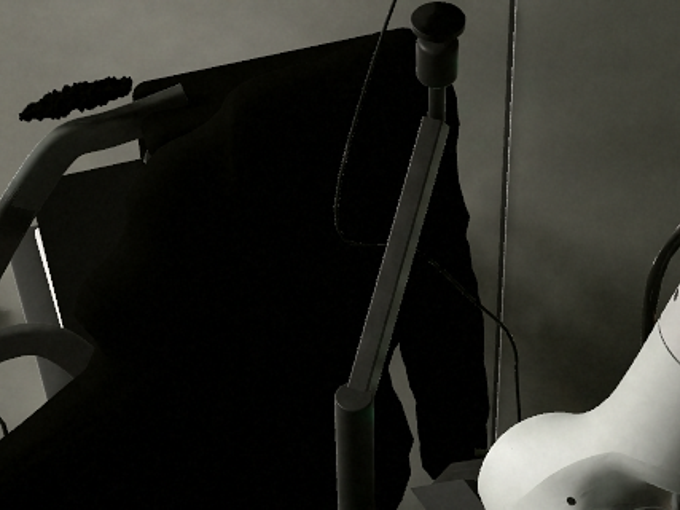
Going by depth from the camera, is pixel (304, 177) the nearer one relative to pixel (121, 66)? Yes.
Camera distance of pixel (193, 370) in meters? 2.32 metres.
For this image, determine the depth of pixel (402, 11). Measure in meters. 2.57 metres.
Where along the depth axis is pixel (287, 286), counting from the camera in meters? 2.28 metres.
